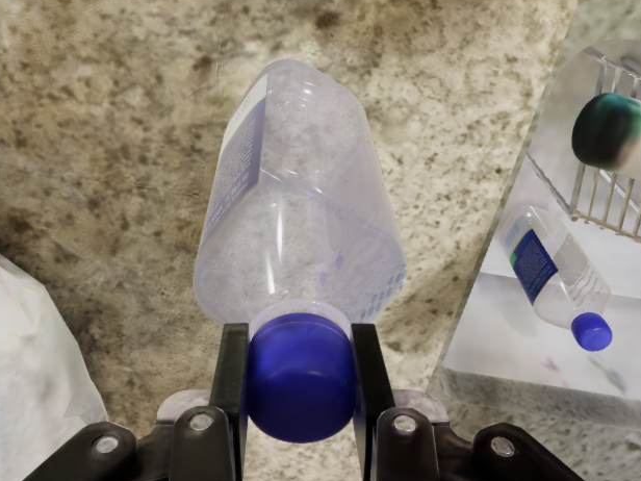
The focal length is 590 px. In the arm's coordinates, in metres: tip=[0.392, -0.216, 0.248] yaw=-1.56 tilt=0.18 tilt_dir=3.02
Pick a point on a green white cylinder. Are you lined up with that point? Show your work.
Green white cylinder: pixel (611, 125)
Spot straight below the gripper: (303, 136)
Offset right in the picture ≈ 0.199 m
Offset up in the picture ≈ -0.024 m
Picture right, in the arm's axes = (cos(yaw), sin(yaw)) = (cos(-1.56), sin(-1.56)) = (0.011, -1.000)
Picture up, in the arm's axes = (-sin(yaw), cos(yaw)) = (1.000, 0.011)
Move = offset right * picture right + offset up * picture up = 0.199 * (0.011, -1.000) + (-0.024) * (1.000, 0.011) = (-0.022, -0.199) m
Goal = tip + move = (0.392, -0.216) + (-0.022, -0.199) = (0.370, -0.415) m
Distance to move = sqrt((-0.022)^2 + (-0.199)^2) = 0.200 m
Lined up (within 0.02 m)? 0.200 >= 0.02, so no
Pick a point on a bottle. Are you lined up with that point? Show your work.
Bottle: pixel (273, 180)
Spot straight below the gripper: (303, 136)
Offset right in the picture ≈ -0.010 m
Offset up in the picture ≈ 0.037 m (measured parallel to the ground, though from here the point appears below the landing spot)
Picture right, in the arm's axes = (cos(yaw), sin(yaw)) = (cos(-1.56), sin(-1.56)) = (0.011, -1.000)
Picture up, in the arm's axes = (-sin(yaw), cos(yaw)) = (1.000, 0.011)
Move = offset right * picture right + offset up * picture up = -0.010 * (0.011, -1.000) + 0.037 * (1.000, 0.011) = (0.037, 0.010) m
Goal = tip + move = (0.392, -0.216) + (0.037, 0.010) = (0.429, -0.206) m
Distance to move = sqrt(0.037^2 + 0.010^2) = 0.038 m
Lined up (within 0.02 m)? 0.038 >= 0.02, so no
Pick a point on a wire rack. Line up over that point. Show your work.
Wire rack: pixel (565, 207)
Spot straight below the gripper: (303, 136)
Offset right in the picture ≈ 0.214 m
Offset up in the picture ≈ -0.123 m
Picture right, in the arm's axes = (cos(yaw), sin(yaw)) = (cos(-1.56), sin(-1.56)) = (0.011, -1.000)
Picture up, in the arm's axes = (-sin(yaw), cos(yaw)) = (1.000, 0.011)
Move = offset right * picture right + offset up * picture up = 0.214 * (0.011, -1.000) + (-0.123) * (1.000, 0.011) = (-0.121, -0.215) m
Goal = tip + move = (0.392, -0.216) + (-0.121, -0.215) = (0.271, -0.431) m
Distance to move = sqrt((-0.121)^2 + (-0.215)^2) = 0.247 m
Lined up before moving (within 0.02 m)? 0.247 >= 0.02, so no
